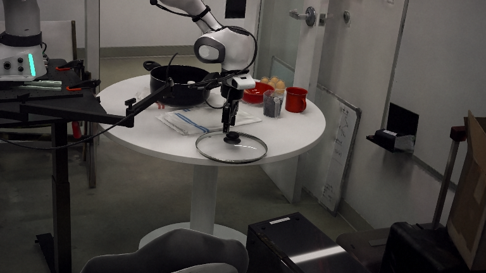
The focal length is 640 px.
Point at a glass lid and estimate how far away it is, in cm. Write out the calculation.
Position in the image: (240, 148)
Edges: (196, 147), (267, 147)
Apparent size = 267 − 196 = 71 px
True size ≈ 24.4 cm
Depth = focal length × true size / apparent size = 640 × 24.4 / 71 = 219.9 cm
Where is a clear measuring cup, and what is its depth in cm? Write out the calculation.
Position in the image: (273, 111)
Edges: (263, 102), (281, 106)
Apparent size = √((281 − 263)² + (106 − 102)²) = 18 px
True size ≈ 7.2 cm
Depth = focal length × true size / apparent size = 640 × 7.2 / 18 = 256.0 cm
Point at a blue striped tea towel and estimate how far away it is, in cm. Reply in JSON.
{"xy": [177, 119], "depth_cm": 234.0}
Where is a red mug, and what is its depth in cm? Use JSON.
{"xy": [295, 97], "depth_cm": 250.0}
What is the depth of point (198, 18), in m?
2.094
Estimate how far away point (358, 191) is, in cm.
307.3
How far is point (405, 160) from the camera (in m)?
2.709
